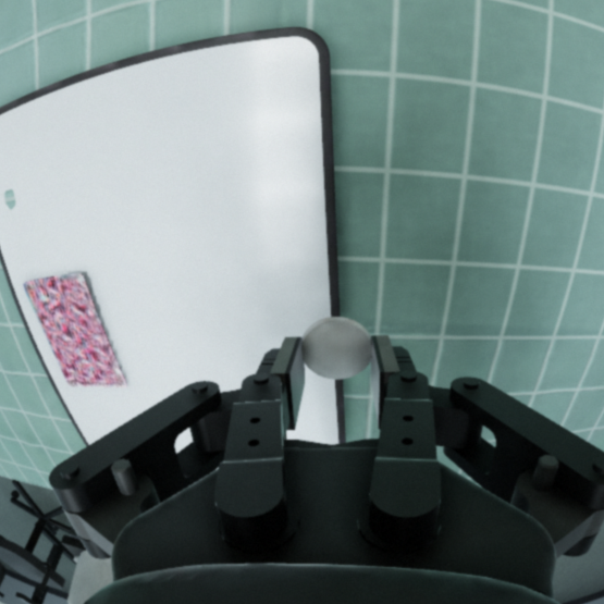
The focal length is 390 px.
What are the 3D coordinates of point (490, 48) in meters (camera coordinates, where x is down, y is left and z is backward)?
(-0.121, -0.084, -0.141)

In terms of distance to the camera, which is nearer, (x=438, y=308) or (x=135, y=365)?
(x=438, y=308)

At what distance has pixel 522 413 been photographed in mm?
87

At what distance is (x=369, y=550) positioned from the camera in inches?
2.17

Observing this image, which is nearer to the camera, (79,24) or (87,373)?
(79,24)

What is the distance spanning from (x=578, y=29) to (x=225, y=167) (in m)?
0.192

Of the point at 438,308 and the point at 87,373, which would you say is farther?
the point at 87,373

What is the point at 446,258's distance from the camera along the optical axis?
0.195 meters

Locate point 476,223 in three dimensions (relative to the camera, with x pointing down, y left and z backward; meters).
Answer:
(-0.041, -0.088, -0.184)

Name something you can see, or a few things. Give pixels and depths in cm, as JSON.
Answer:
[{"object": "round grey lid", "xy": [328, 342], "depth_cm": 15.2}]

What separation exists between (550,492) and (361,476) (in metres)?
0.044

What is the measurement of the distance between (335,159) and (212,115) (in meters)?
0.062

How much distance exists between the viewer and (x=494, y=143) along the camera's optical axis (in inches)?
6.42

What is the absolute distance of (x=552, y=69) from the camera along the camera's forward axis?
140 millimetres

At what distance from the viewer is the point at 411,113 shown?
0.163 metres

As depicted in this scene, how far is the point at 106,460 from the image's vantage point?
0.079 metres

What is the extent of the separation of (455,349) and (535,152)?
12.3cm

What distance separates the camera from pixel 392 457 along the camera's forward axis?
7.0cm
